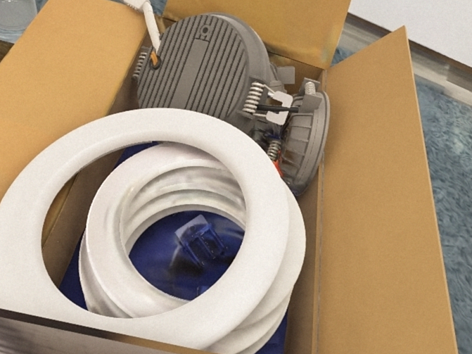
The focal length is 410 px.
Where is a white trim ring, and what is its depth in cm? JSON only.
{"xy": [19, 247], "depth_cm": 19.7}
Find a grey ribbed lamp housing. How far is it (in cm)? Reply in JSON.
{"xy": [228, 65], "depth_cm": 27.8}
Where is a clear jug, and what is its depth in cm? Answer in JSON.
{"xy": [5, 8], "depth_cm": 72.7}
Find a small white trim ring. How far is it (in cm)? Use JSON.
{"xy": [116, 259], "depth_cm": 20.7}
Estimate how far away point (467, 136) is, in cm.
98.4
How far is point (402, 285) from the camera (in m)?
0.214
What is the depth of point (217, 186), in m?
0.265
